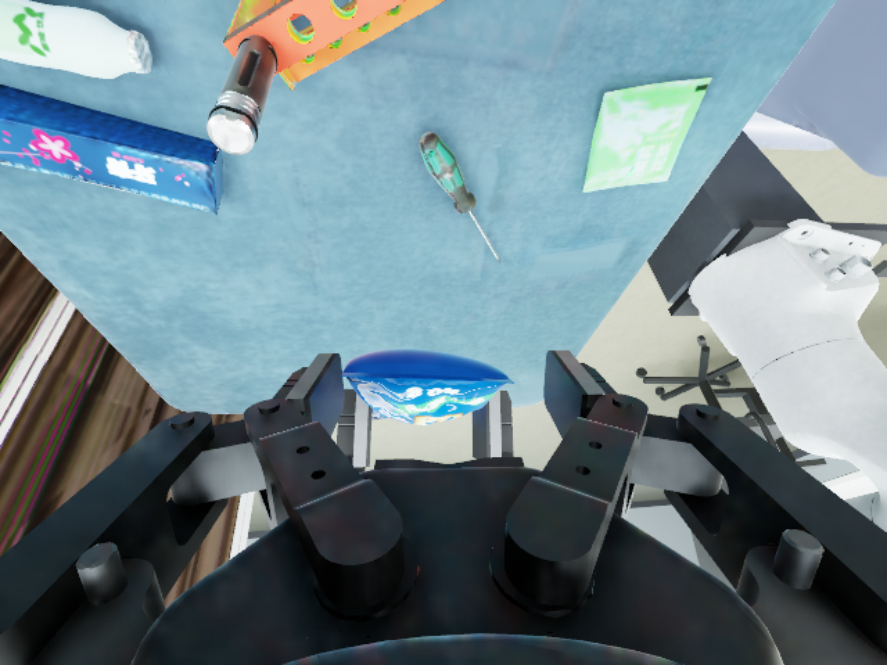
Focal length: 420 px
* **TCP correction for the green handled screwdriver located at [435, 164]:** Left 0.3 cm; up 8.6 cm.
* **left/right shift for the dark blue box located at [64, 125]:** Left 27.1 cm.
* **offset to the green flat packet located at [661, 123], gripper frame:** Right 19.6 cm; up 12.0 cm; forward 26.3 cm.
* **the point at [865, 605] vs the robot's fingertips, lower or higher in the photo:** Lower.
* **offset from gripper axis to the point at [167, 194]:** Left 22.8 cm; up 6.1 cm.
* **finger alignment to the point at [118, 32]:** Left 20.4 cm; up 16.0 cm.
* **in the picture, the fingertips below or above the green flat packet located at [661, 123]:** Below.
